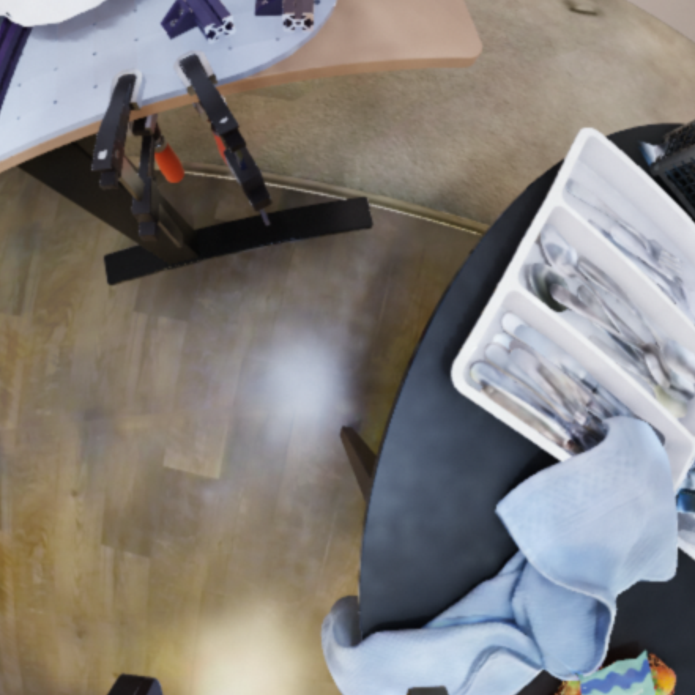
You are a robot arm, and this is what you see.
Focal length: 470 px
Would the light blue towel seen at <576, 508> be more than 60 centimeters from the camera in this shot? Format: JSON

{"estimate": false}

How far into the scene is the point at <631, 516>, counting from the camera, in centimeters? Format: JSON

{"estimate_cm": 35.1}

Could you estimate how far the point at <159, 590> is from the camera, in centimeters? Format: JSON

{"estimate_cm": 108.2}

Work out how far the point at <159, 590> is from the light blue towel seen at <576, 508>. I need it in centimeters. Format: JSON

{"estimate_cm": 113.1}

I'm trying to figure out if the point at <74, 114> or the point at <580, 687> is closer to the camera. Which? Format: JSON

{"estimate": "point at <74, 114>"}

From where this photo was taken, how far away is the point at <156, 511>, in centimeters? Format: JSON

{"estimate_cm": 108.8}

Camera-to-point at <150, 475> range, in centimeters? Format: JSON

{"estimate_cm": 108.9}

